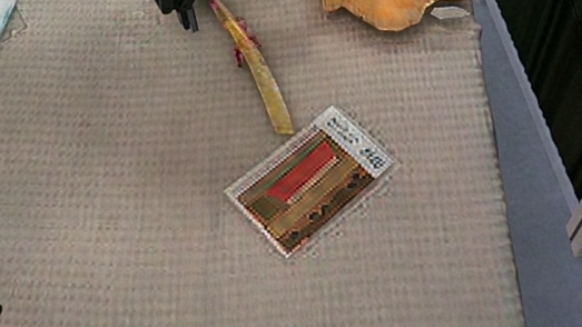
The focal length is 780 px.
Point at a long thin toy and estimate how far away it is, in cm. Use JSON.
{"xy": [249, 52], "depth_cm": 80.6}
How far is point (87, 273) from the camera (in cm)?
69.7
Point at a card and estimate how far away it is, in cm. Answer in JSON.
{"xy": [318, 182], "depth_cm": 72.6}
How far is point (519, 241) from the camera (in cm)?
139.0
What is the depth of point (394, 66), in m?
0.797
